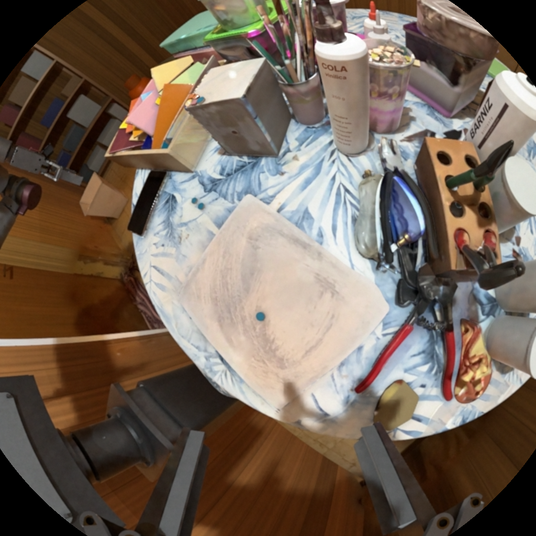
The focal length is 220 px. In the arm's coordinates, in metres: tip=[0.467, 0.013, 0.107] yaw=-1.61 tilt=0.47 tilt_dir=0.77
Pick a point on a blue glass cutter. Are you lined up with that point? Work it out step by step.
Blue glass cutter: at (401, 215)
Where the gripper would land: (322, 348)
Gap right in the image ≈ 0.115 m
Gap up in the image ≈ 0.178 m
Image right, in the arm's axes = (cos(yaw), sin(yaw)) = (cos(-1.61), sin(-1.61)) = (-0.039, -0.999)
Image up, in the arm's axes = (-sin(yaw), cos(yaw)) = (0.999, -0.039)
Move = gap right · image right + gap up · image up = 0.115 · (-0.039, -0.999) + 0.178 · (0.999, -0.039) = (0.173, -0.122) m
Goal = tip + move = (0.467, 0.013) + (0.173, -0.122) = (0.640, -0.109) m
Distance to move = √(0.173² + (-0.122)²) = 0.212 m
Lined up (within 0.02 m)? 0.212 ≥ 0.02, so no
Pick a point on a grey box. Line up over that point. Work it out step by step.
Grey box: at (259, 114)
Where the gripper would land: (322, 348)
Gap right in the image ≈ -0.061 m
Gap up in the image ≈ 0.327 m
Image right, in the arm's axes = (cos(yaw), sin(yaw)) = (cos(-1.61), sin(-1.61)) = (-0.039, -0.999)
Image up, in the arm's axes = (-sin(yaw), cos(yaw)) = (0.999, -0.039)
Move = gap right · image right + gap up · image up = -0.061 · (-0.039, -0.999) + 0.327 · (0.999, -0.039) = (0.329, 0.048) m
Goal = tip + move = (0.467, 0.013) + (0.329, 0.048) = (0.796, 0.061) m
Distance to move = √(0.329² + 0.048²) = 0.332 m
Already lined up (within 0.02 m)? 0.332 ≥ 0.02, so no
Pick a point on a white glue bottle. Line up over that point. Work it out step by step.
White glue bottle: at (340, 53)
Where the gripper would land: (322, 348)
Gap right in the image ≈ 0.060 m
Gap up in the image ≈ 0.303 m
Image right, in the arm's axes = (cos(yaw), sin(yaw)) = (cos(-1.61), sin(-1.61)) = (-0.039, -0.999)
Image up, in the arm's axes = (-sin(yaw), cos(yaw)) = (0.999, -0.039)
Move = gap right · image right + gap up · image up = 0.060 · (-0.039, -0.999) + 0.303 · (0.999, -0.039) = (0.300, -0.072) m
Goal = tip + move = (0.467, 0.013) + (0.300, -0.072) = (0.767, -0.059) m
Distance to move = √(0.300² + (-0.072)²) = 0.309 m
Already lined up (within 0.02 m)? 0.309 ≥ 0.02, so no
